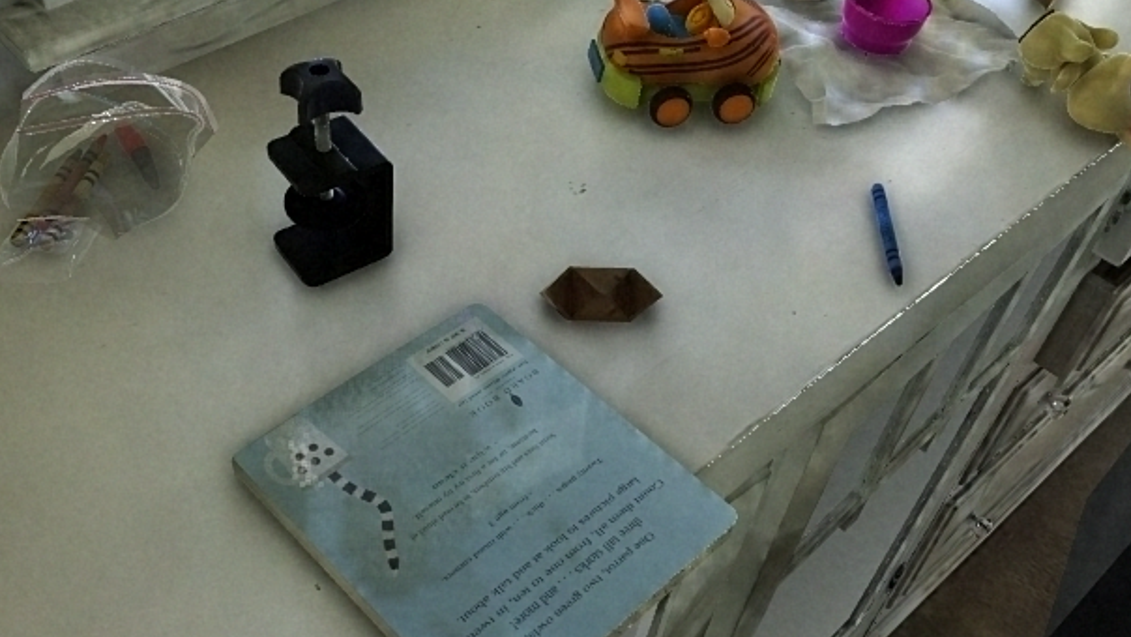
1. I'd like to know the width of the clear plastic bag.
roughly 0.092 m
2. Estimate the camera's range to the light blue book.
roughly 0.526 m
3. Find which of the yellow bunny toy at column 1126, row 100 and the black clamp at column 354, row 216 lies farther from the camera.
the yellow bunny toy
